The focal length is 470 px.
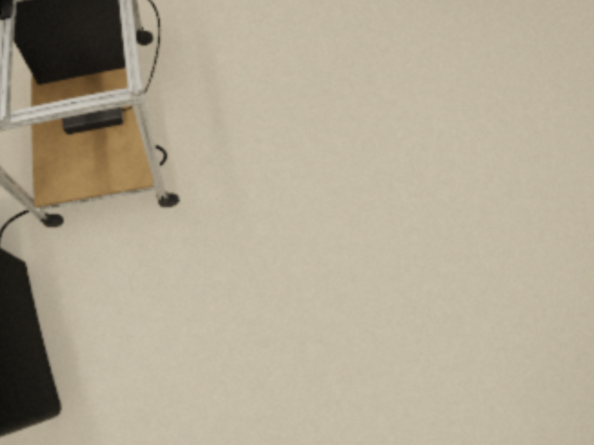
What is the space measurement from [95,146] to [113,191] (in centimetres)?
12.3

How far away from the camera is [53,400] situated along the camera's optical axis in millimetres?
908

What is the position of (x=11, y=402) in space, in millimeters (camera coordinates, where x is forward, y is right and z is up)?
(687, -504, -336)

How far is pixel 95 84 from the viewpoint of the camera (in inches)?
39.89

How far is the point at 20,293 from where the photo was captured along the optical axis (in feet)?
3.03

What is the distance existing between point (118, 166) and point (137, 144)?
0.07 m

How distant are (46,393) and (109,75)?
77.0cm

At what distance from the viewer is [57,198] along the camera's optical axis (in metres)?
0.92

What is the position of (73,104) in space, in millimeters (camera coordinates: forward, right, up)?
(620, -329, 177)

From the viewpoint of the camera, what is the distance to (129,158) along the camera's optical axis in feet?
3.21

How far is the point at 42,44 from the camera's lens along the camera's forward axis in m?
0.85

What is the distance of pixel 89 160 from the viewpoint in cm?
95.8

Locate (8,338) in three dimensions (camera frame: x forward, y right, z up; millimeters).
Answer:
(771, -560, -237)

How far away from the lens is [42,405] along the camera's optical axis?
83.1cm

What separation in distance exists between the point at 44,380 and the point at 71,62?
744mm

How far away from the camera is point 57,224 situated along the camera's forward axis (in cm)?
104.3

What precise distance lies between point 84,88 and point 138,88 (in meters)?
0.50
